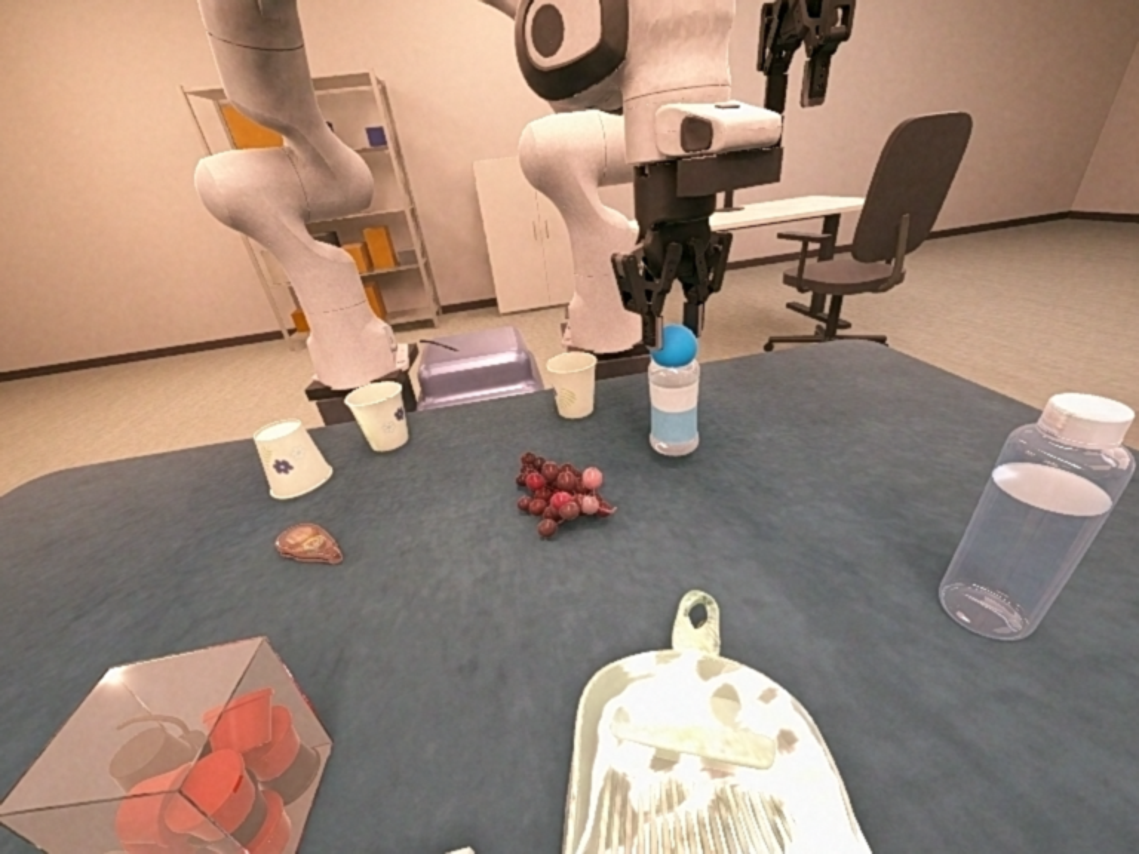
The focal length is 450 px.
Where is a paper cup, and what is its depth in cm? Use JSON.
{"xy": [577, 402], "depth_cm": 66.6}
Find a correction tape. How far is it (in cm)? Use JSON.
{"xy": [286, 543], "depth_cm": 48.1}
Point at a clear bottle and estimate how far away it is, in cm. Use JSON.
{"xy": [1007, 581], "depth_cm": 30.2}
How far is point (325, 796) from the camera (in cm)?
28.7
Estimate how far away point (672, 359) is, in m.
0.476
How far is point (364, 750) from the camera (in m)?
0.308
